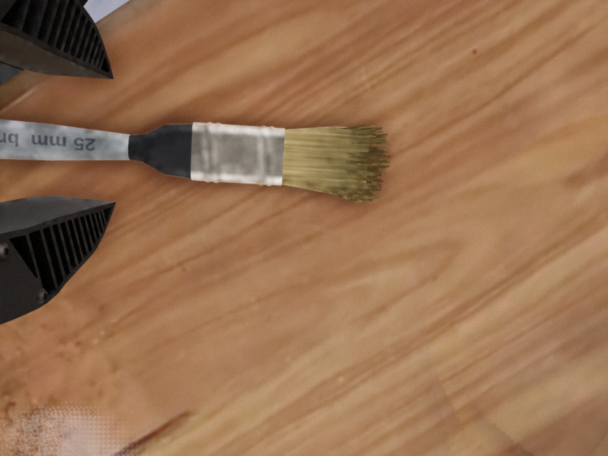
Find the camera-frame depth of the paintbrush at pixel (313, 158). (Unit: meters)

0.189 meters.

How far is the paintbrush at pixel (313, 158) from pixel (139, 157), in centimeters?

6.4 centimeters.

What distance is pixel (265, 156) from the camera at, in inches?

7.4 inches.

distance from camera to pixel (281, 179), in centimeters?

18.9 centimeters.

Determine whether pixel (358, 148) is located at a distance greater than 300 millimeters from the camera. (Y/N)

N.

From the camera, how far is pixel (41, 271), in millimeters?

142 millimeters.

